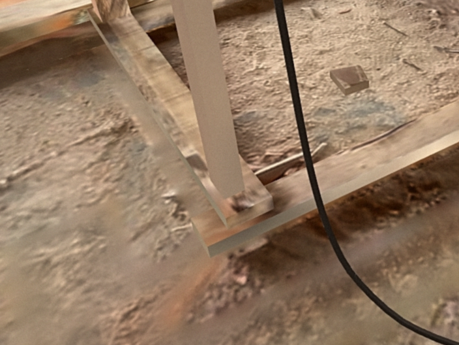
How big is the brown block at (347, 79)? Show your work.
True span ≈ 4.7 cm
Edges: (335, 84), (365, 74)
Span in pixels = √((365 − 335)² + (84 − 74)²) = 32 px
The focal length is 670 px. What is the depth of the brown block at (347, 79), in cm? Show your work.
Distance = focal length × true span ÷ span in pixels = 670 × 4.7 ÷ 32 = 98.4 cm
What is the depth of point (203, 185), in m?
0.811
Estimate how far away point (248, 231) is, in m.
0.787
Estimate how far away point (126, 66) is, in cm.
101.6
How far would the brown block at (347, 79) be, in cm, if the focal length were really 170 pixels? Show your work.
Distance = focal length × true span ÷ span in pixels = 170 × 4.7 ÷ 32 = 25.0 cm
